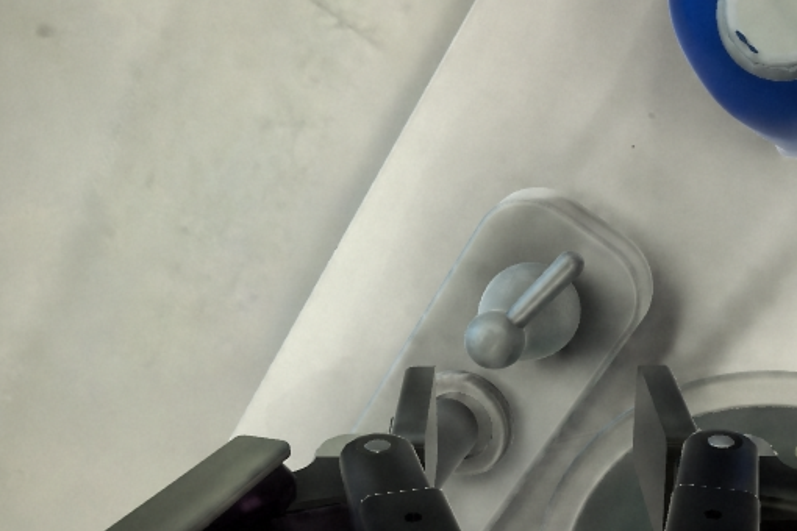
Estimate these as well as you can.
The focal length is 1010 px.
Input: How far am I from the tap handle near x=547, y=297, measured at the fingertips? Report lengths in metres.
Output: Approximately 0.057 m.
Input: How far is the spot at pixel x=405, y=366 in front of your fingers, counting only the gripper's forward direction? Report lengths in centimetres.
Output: Still 11.4 cm.
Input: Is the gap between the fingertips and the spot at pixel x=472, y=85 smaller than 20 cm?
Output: yep
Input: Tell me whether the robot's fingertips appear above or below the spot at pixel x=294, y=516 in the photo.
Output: In the photo, the robot's fingertips are above the spot at pixel x=294, y=516.
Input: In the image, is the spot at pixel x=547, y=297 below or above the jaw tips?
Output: In the image, the spot at pixel x=547, y=297 is above the jaw tips.
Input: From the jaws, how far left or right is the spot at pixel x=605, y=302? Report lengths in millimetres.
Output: Probably 25 mm to the right.
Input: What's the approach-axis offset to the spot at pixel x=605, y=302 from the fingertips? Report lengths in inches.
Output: 3.8 in or so.
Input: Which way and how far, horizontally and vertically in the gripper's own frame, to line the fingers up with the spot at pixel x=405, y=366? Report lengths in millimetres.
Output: Go 37 mm to the left and 35 mm down.
